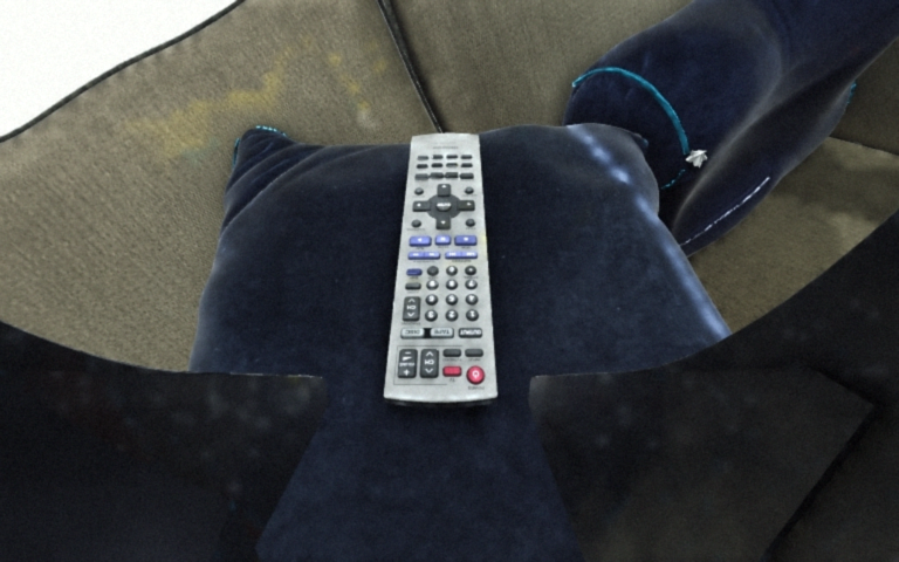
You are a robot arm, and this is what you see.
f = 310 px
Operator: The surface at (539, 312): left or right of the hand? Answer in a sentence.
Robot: Relative to my fingers, the surface at (539, 312) is on my right.
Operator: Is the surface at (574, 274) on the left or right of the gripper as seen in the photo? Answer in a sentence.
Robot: The lateral correction needed for the surface at (574, 274) is to the right.
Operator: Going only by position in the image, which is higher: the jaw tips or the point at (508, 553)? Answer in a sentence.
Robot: The jaw tips are higher in the image.
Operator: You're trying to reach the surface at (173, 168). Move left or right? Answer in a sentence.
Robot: To reach the surface at (173, 168), the hand has to go left.
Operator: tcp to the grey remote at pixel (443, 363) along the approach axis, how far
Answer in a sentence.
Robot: The approach-axis offset between the TCP and the grey remote at pixel (443, 363) is 26mm.
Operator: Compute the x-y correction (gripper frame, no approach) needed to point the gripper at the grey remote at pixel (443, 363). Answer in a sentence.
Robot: The alignment correction needed for the grey remote at pixel (443, 363) in the tool frame is 5mm to the right and 10mm down.
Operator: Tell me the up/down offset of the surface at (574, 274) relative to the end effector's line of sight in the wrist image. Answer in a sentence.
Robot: The vertical component of the surface at (574, 274)'s offset from the gripper axis, in the wrist image, is 14mm up.
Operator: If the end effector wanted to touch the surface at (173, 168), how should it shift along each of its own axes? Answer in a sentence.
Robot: Using the gripper's own axes, the move from the fingertips to the surface at (173, 168) is 262mm to the left, 56mm up and 238mm forward.
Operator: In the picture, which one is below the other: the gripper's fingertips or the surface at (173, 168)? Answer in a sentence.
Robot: In the picture, the gripper's fingertips are below the surface at (173, 168).
